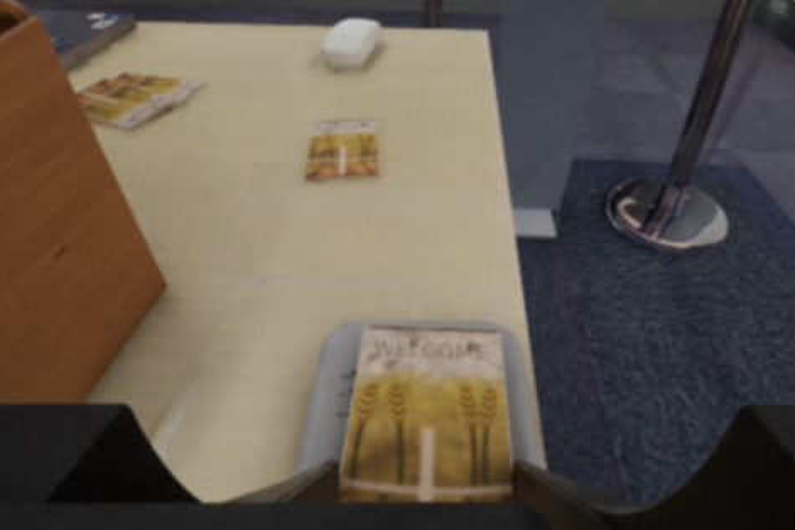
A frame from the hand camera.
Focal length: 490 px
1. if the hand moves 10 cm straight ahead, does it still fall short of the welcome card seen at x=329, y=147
yes
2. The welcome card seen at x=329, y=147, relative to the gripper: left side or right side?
left
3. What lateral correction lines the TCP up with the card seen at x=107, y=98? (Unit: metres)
left by 0.275 m
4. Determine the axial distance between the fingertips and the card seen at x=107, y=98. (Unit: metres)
0.335 m
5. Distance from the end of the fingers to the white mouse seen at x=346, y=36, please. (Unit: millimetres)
440 mm
